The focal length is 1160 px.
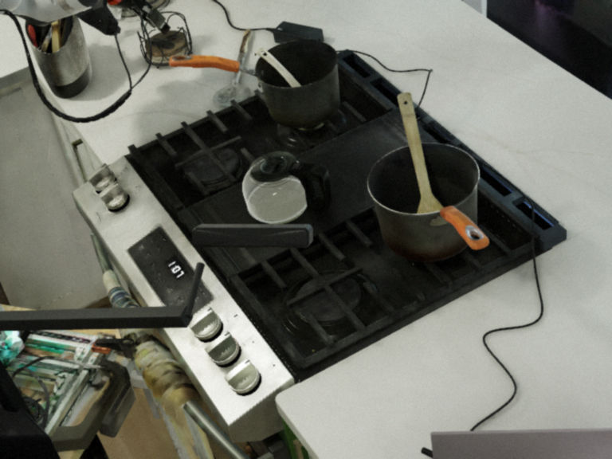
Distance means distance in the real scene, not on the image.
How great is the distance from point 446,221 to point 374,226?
0.270 m

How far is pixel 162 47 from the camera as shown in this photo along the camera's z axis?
105.74 inches

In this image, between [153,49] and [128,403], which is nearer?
[128,403]

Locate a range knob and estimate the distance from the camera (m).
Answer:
(246, 380), 1.907 m

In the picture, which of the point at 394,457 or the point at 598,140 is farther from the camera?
the point at 598,140

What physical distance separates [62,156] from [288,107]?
2.950ft

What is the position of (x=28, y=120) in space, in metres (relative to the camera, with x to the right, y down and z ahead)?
(-0.689, -0.270, 2.890)

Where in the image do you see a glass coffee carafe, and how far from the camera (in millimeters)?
(280, 195), 2121 millimeters

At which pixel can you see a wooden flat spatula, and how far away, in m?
(429, 204), 2.043 m

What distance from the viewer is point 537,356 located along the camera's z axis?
1.870 metres

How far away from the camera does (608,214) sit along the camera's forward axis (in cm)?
209.4

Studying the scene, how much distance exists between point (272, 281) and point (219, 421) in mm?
307

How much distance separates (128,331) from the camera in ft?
7.354

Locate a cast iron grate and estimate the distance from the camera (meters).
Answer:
(421, 298), 1.970 meters

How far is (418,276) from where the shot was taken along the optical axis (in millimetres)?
2080

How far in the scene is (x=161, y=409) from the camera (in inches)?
87.61

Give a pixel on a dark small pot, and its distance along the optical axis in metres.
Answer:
(314, 96), 2.319 metres

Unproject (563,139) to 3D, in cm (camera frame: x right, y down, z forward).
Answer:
(50.4, -17.7, 227.5)

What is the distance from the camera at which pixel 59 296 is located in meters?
3.239

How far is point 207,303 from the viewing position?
2079mm

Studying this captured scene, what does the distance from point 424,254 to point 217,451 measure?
770 millimetres
